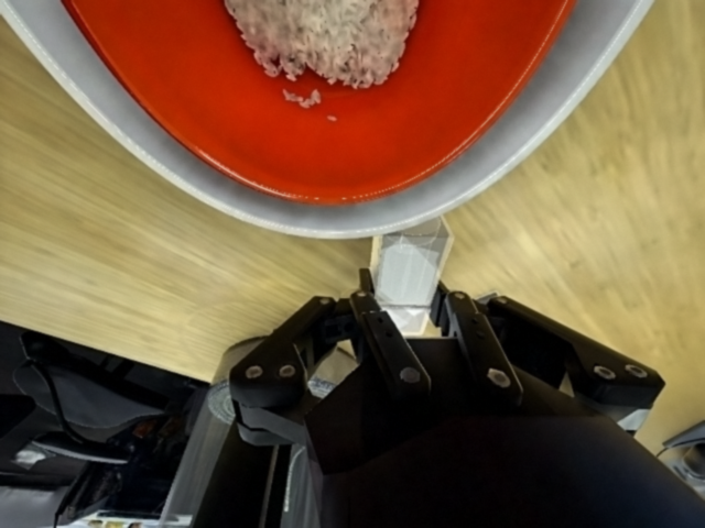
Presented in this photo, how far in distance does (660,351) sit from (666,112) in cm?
27.4

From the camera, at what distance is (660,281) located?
188 mm

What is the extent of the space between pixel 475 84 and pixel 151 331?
0.299 metres

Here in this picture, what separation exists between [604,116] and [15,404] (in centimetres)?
152.6

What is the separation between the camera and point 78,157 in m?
0.128

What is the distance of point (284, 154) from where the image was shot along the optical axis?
0.298 feet

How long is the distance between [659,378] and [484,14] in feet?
0.398

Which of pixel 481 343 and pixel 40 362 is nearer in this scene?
pixel 481 343

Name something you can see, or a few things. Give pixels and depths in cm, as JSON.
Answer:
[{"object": "orange bowl", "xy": [177, 46], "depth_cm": 7.2}, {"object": "white grains", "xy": [394, 13], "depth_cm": 8.3}]

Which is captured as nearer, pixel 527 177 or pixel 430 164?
pixel 430 164

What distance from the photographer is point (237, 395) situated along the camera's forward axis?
0.246ft

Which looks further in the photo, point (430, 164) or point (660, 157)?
point (660, 157)

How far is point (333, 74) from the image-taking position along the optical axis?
96 millimetres

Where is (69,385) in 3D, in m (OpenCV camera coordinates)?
(-1.088, 0.469, 0.950)

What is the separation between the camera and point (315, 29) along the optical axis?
3.35 inches

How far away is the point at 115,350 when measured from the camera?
25.3 cm

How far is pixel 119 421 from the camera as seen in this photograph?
4.027 feet

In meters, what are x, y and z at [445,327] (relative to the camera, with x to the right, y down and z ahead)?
(0.049, 0.033, 0.130)
